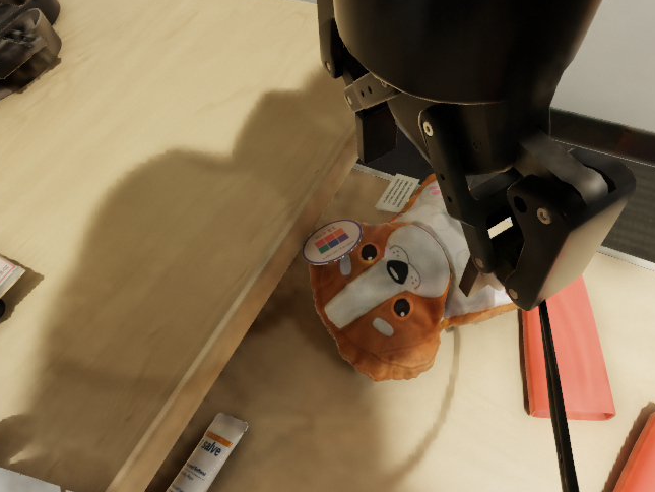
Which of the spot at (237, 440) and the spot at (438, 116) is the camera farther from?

the spot at (237, 440)

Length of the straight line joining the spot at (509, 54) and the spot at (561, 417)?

9.8 cm

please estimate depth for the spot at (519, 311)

28.5 cm

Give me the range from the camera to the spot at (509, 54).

10.2 cm

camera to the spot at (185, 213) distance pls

27.6 cm

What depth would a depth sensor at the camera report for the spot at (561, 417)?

12.1 cm

